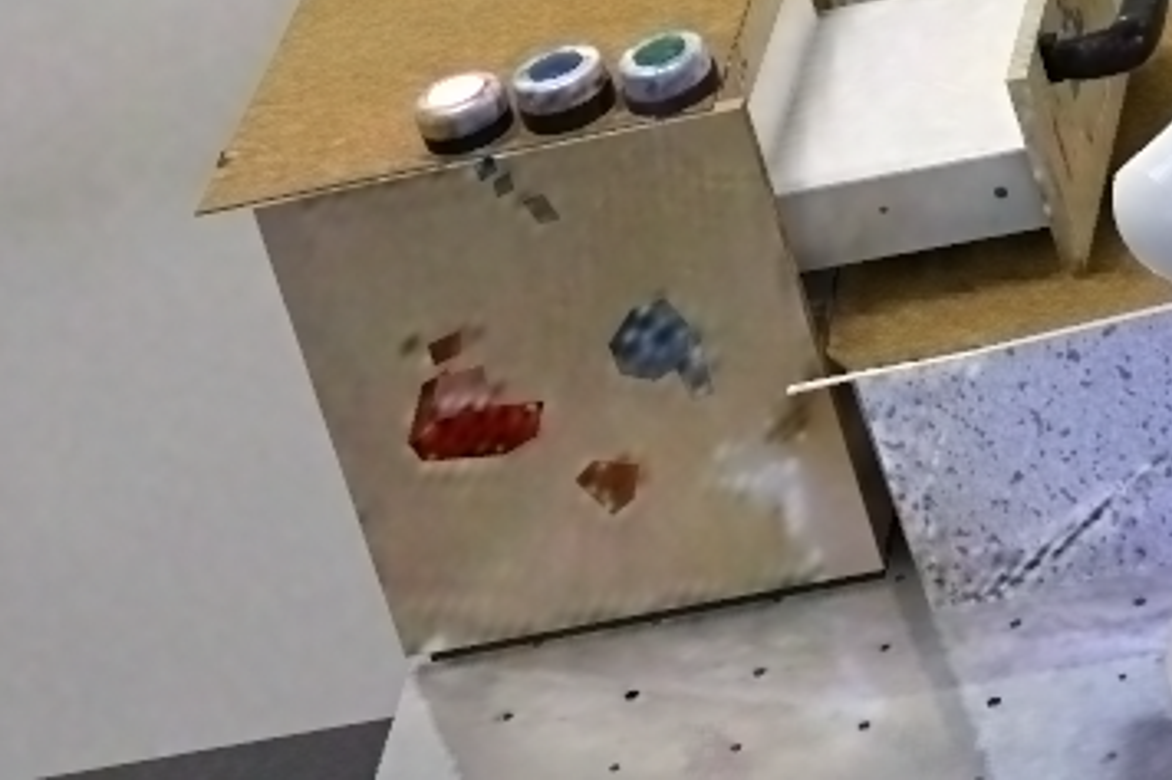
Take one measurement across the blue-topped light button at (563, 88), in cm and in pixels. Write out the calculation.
Real size ≈ 7.1 cm
Edge pixels: (516, 105), (608, 74)
Size in the image = √((608 − 516)² + (105 − 74)²) = 97 px
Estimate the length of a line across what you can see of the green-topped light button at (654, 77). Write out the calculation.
Real size ≈ 7.0 cm
Edge pixels: (622, 88), (713, 58)
Size in the image = √((713 − 622)² + (88 − 58)²) = 96 px
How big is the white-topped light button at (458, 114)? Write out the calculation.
Real size ≈ 7.1 cm
Edge pixels: (418, 128), (510, 97)
Size in the image = √((510 − 418)² + (128 − 97)²) = 97 px
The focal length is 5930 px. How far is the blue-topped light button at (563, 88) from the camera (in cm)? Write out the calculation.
Distance from the camera = focal length × real size ÷ size in the image = 5930 × 7.1 ÷ 97 = 434.1 cm
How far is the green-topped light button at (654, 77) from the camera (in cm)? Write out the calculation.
Distance from the camera = focal length × real size ÷ size in the image = 5930 × 7.0 ÷ 96 = 432.4 cm
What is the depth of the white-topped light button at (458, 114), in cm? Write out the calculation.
Distance from the camera = focal length × real size ÷ size in the image = 5930 × 7.1 ÷ 97 = 434.1 cm
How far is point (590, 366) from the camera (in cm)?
442.3
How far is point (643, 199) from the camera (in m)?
4.349
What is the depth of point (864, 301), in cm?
444.2
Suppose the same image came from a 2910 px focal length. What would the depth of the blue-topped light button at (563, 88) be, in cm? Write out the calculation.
Distance from the camera = focal length × real size ÷ size in the image = 2910 × 7.1 ÷ 97 = 213.0 cm
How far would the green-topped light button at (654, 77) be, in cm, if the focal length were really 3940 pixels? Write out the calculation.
Distance from the camera = focal length × real size ÷ size in the image = 3940 × 7.0 ÷ 96 = 287.3 cm
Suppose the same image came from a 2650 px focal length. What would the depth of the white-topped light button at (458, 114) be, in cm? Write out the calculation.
Distance from the camera = focal length × real size ÷ size in the image = 2650 × 7.1 ÷ 97 = 194.0 cm
